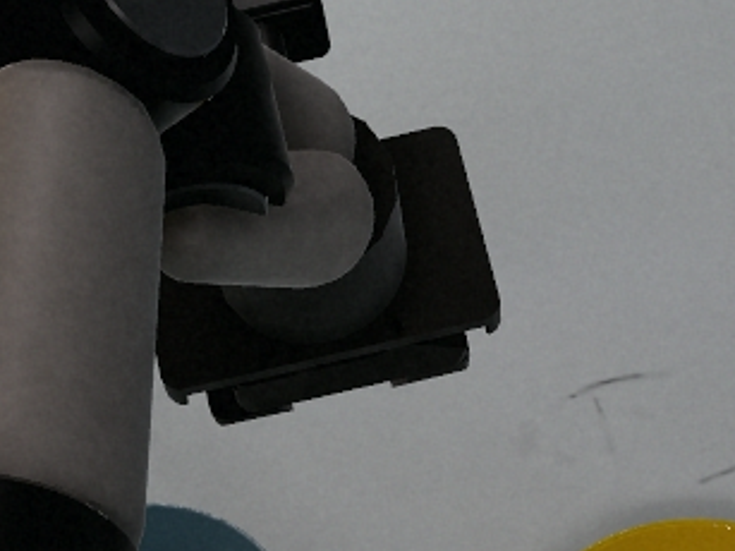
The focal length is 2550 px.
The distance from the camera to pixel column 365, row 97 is 1.303 m.
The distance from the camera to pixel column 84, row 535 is 0.496 m.
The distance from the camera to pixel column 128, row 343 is 0.536 m.
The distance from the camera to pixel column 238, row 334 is 0.749 m.
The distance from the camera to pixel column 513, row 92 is 1.308 m.
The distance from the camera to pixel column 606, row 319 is 1.193 m.
